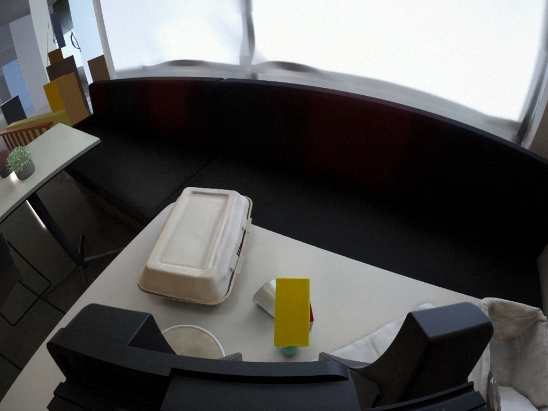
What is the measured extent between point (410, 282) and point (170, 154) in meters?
1.203

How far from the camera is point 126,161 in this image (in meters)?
1.225

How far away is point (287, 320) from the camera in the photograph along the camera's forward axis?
0.201 m

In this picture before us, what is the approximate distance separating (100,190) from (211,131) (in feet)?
2.050

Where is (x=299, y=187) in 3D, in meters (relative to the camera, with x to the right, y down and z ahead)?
(0.098, -0.070, 0.981)

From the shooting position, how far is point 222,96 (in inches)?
39.64

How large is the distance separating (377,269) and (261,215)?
20.47 inches

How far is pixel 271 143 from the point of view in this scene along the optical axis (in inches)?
39.79

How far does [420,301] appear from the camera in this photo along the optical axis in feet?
1.183

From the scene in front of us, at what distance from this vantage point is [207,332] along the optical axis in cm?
23.9

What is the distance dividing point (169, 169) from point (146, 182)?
127 mm

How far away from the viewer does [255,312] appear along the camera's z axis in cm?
37.0

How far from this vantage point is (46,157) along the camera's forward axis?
0.816m

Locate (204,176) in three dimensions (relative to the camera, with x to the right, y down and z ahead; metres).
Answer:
(-0.295, -0.123, 1.070)

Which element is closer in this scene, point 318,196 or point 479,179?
point 479,179

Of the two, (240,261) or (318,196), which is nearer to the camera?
(240,261)

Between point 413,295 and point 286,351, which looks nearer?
point 286,351
